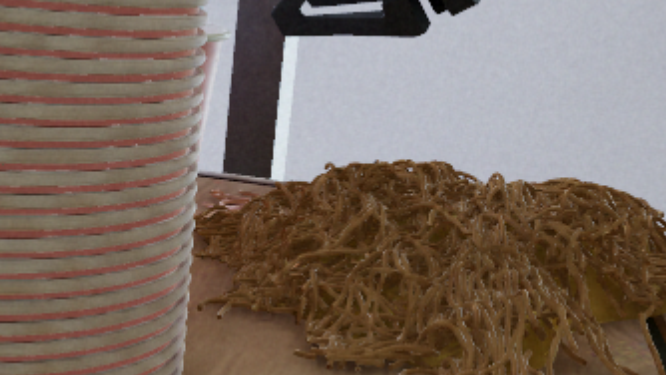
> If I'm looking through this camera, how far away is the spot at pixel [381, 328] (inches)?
22.4
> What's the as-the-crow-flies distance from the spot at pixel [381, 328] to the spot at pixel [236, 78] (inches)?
20.6
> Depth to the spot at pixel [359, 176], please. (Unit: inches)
26.9
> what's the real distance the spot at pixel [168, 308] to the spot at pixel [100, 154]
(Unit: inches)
3.3
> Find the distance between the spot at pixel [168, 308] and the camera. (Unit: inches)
17.9
